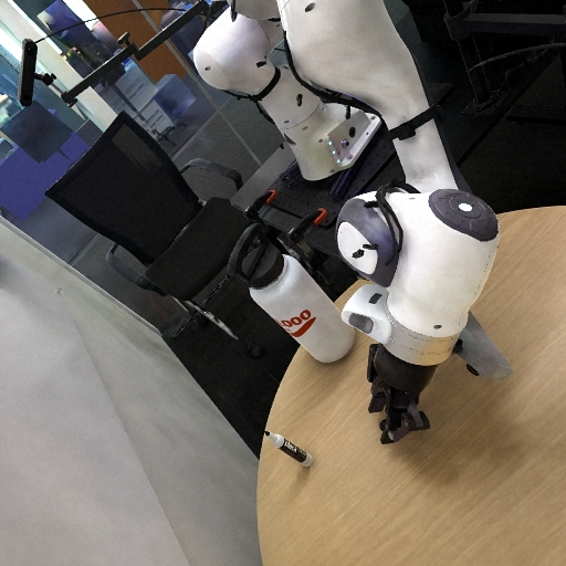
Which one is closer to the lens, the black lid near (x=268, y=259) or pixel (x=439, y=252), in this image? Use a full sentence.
Between the black lid near (x=268, y=259) and pixel (x=439, y=252), the one that comes first in depth is pixel (x=439, y=252).
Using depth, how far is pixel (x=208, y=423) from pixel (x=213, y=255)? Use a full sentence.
A string stretched from pixel (x=208, y=423) to pixel (x=213, y=255) would measure 63.9 cm.
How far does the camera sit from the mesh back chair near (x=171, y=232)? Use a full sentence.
The estimated depth of the mesh back chair near (x=171, y=232) from the camera is 207.3 cm.
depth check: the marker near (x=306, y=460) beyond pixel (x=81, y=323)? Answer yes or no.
No.
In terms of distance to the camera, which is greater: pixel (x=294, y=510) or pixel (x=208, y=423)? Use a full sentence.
Comparing pixel (x=208, y=423) and pixel (x=294, y=510), the more distant object is pixel (x=208, y=423).
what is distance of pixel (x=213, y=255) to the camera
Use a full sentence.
The distance between the lens and pixel (x=213, y=255) is 177.0 cm.
